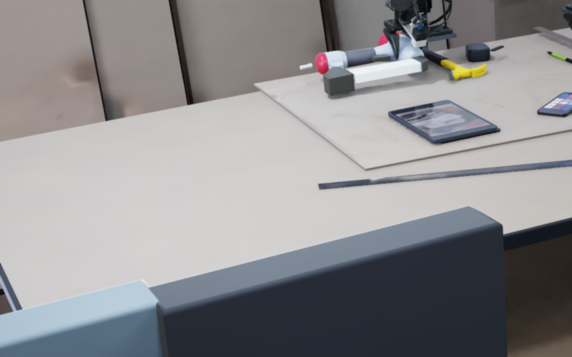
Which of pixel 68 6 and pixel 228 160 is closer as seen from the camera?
pixel 228 160

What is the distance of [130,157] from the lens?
3.130 meters

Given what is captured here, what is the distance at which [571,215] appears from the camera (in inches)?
101.17

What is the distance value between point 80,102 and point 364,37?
3.380 feet

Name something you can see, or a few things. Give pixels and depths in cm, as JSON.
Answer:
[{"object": "black tablet", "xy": [427, 122], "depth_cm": 311.7}, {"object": "long black straightedge", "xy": [419, 175], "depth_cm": 283.7}, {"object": "black phone", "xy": [559, 104], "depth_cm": 317.4}]

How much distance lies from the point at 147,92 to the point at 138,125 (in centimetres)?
84.7

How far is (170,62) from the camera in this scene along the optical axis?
4204mm

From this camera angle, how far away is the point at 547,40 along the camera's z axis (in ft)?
12.321

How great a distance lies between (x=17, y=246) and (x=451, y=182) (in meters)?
0.903

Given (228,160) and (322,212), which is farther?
(228,160)

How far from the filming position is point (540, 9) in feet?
14.455

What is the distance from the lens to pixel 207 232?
2648mm

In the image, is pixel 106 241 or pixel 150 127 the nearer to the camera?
pixel 106 241

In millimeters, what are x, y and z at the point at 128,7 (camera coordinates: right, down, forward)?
(-491, -535, 4151)

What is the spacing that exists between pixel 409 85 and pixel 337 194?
0.760m

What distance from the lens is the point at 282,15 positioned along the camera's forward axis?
14.289 feet

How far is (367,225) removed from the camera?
8.564 feet

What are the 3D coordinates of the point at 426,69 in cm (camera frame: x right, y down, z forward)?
(36.4, -28.3, 344.3)
